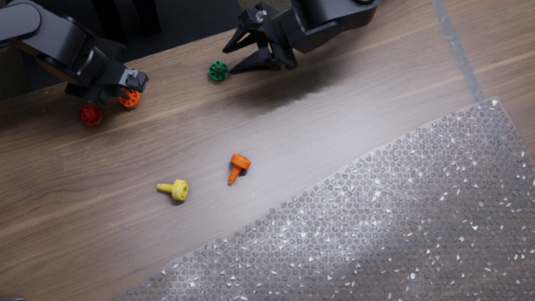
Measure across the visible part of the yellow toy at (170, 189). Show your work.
Real size ≈ 4.7 cm
Opposite edges: (160, 189), (188, 189)
Size in pixels = 188 - 160 = 28 px
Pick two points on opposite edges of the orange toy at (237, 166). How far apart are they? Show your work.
Real size ≈ 5.2 cm
Opposite edges: (229, 183), (243, 156)
Size in pixels = sqrt((243 - 229)^2 + (183 - 156)^2) = 30 px
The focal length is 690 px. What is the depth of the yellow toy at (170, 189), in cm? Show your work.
Depth = focal length * real size / size in pixels = 690 * 4.7 / 28 = 115.8 cm
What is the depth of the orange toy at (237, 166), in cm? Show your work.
Depth = focal length * real size / size in pixels = 690 * 5.2 / 30 = 119.6 cm
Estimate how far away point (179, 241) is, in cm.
112.7
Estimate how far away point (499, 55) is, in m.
1.239
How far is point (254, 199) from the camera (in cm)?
115.1
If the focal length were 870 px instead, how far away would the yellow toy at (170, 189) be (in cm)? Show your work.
Depth = focal length * real size / size in pixels = 870 * 4.7 / 28 = 146.0 cm
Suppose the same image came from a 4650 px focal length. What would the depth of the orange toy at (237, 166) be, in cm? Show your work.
Depth = focal length * real size / size in pixels = 4650 * 5.2 / 30 = 806.0 cm
